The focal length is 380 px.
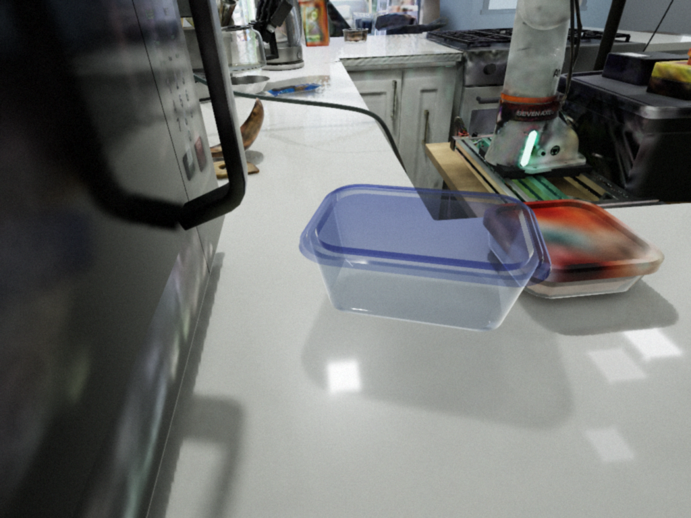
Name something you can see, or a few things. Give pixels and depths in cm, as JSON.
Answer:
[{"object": "dark teal cable", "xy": [320, 104], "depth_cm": 70.4}]

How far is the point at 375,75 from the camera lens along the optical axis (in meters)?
1.57

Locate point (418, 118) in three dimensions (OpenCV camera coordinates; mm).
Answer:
(324, -623, 1694)

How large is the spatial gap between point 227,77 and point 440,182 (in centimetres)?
178.6

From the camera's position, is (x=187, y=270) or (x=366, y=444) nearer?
(x=366, y=444)

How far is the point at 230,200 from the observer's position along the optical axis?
21.9 cm

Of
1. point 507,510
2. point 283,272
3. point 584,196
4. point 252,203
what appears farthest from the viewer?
point 584,196

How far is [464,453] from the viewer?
20.1cm

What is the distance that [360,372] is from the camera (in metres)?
0.25

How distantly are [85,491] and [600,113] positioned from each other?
1031 mm

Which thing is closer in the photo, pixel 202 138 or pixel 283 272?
pixel 202 138

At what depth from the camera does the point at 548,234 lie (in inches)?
12.45

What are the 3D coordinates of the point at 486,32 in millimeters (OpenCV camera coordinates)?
(694, -1112, 1880)

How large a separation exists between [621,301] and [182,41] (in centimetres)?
38.0

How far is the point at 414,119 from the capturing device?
5.543ft

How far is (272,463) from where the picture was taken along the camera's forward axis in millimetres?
199

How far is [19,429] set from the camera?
0.09 m

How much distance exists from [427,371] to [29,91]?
0.23 meters
